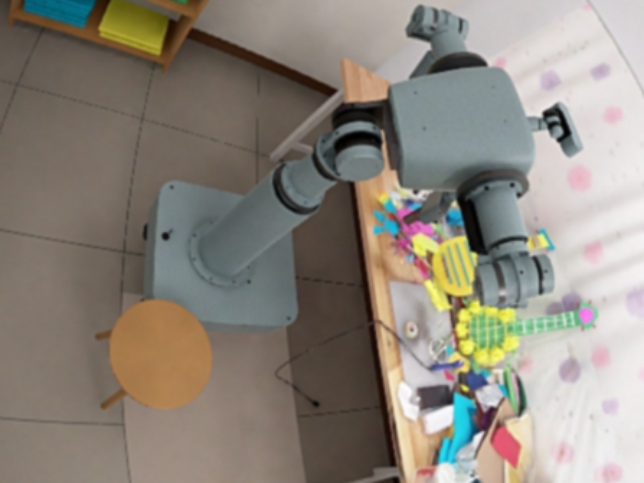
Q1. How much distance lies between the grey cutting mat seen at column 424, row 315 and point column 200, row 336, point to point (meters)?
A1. 0.75 m.

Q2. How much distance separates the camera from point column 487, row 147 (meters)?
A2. 0.84 m.

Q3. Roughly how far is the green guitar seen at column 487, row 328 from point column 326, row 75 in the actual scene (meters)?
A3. 1.92 m.

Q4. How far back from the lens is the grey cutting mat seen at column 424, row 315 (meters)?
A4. 1.47 m.

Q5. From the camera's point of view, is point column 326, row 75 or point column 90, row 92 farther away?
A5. Point column 326, row 75.

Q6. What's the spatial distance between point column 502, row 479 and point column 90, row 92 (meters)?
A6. 2.32 m.

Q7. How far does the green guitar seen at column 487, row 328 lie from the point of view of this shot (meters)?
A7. 1.50 m.

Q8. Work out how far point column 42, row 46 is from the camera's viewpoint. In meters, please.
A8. 1.67 m.

